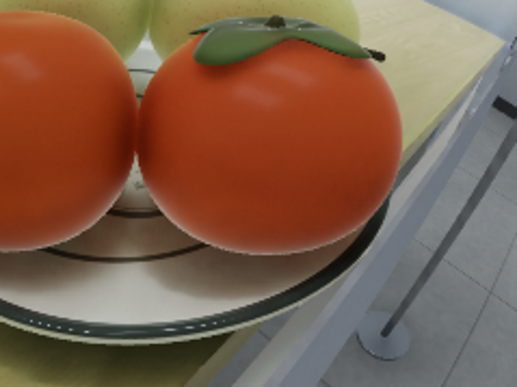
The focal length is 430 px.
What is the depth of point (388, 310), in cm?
110.7
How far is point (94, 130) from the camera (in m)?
0.082
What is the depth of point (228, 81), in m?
0.084
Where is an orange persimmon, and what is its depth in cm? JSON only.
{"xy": [271, 154], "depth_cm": 8.5}
